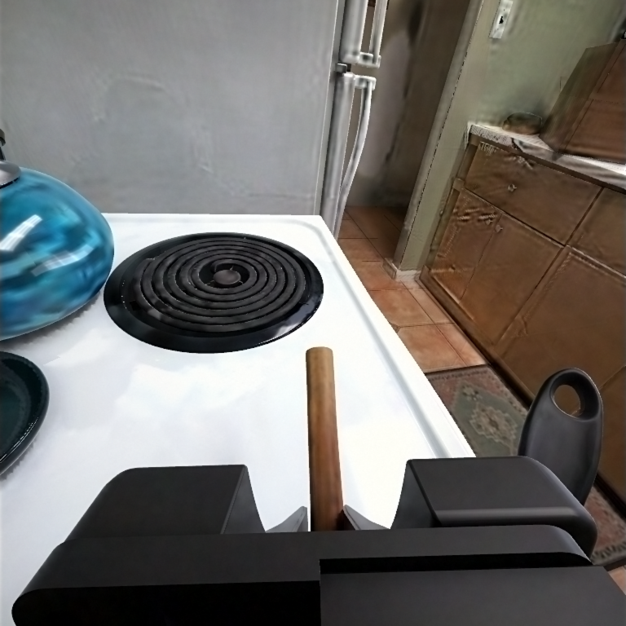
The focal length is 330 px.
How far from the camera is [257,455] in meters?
0.231

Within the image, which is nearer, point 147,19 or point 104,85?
point 147,19

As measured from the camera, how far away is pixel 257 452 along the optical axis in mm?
233

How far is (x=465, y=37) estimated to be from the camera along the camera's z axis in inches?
56.47

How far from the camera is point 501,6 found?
135.0 cm

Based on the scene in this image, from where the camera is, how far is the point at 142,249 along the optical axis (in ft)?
1.389

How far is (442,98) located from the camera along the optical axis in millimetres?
1606

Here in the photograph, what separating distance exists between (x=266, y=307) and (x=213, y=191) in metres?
0.473

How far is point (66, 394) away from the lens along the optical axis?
0.252 meters

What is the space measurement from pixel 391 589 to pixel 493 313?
1769 mm

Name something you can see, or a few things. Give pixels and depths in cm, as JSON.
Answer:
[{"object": "black pan", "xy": [582, 434], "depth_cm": 16.3}, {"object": "refrigerator door", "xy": [333, 177], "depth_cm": 75.3}, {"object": "wooden spoon", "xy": [322, 411], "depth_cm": 15.0}, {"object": "cabinet door", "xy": [507, 280], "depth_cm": 148.4}, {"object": "cabinet drawer", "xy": [553, 195], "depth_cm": 125.6}]

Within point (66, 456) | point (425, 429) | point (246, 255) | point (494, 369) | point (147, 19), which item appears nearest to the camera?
point (66, 456)

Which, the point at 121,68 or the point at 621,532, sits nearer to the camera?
the point at 121,68

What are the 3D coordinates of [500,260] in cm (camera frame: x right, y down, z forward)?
(86.9, -24.3, 151.1)

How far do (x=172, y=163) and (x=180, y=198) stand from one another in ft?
0.232

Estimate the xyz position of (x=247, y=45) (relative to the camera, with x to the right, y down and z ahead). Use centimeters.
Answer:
(-11.5, -46.7, 57.0)

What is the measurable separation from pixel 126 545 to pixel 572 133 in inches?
63.67

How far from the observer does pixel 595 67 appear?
1.143 metres
